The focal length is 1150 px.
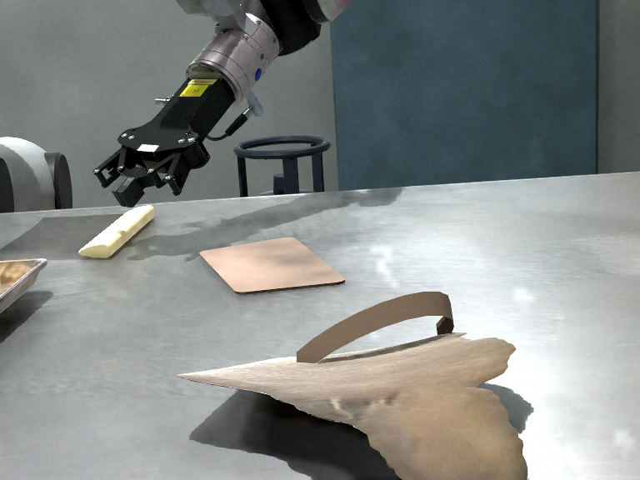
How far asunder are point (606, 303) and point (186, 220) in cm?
46.0

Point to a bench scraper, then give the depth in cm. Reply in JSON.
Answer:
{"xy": [83, 230], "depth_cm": 106.2}

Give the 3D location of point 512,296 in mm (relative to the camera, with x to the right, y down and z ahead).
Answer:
(134, 39, 802)

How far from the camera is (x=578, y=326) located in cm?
73.2

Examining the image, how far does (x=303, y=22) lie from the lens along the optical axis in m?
1.081

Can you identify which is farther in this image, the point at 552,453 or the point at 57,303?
the point at 57,303

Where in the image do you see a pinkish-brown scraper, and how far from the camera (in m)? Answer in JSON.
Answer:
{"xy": [246, 277], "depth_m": 0.877}

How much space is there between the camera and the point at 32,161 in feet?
5.098

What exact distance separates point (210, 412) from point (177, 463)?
2.56 inches

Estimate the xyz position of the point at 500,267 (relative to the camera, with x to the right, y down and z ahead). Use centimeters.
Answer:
(13.8, 2.1, 87.3)

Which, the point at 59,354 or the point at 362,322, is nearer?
the point at 362,322

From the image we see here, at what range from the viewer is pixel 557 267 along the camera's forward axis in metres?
0.867

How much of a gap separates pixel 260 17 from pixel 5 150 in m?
0.565

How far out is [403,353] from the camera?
0.649 metres

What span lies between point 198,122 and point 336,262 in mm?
183

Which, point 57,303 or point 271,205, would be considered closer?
point 57,303

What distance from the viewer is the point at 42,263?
2.819 feet

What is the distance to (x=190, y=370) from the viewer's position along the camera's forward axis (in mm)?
693

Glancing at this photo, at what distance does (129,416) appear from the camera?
24.73 inches
